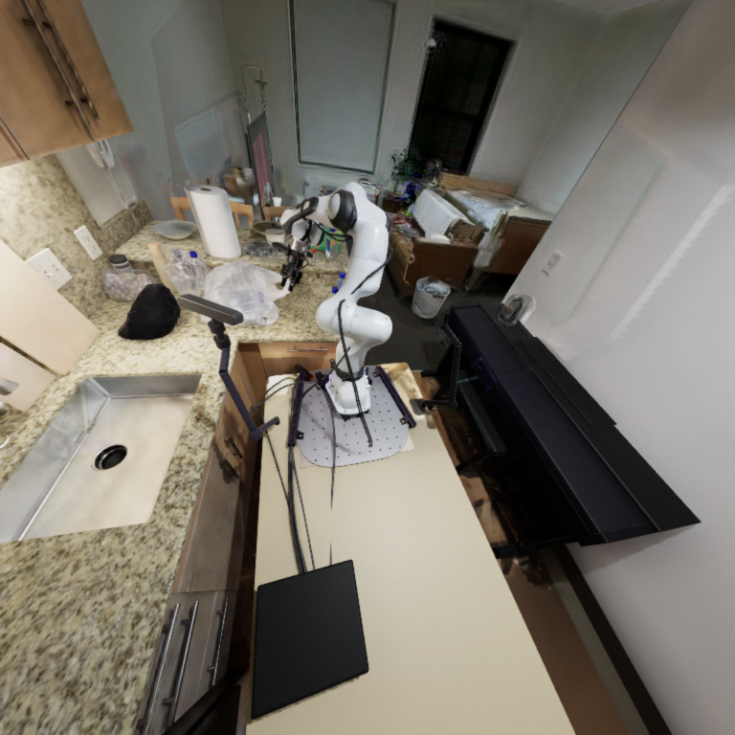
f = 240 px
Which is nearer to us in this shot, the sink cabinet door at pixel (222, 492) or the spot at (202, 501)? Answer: the spot at (202, 501)
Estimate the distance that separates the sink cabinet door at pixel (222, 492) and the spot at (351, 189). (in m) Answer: 1.174 meters
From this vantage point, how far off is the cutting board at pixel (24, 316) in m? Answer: 0.762 meters
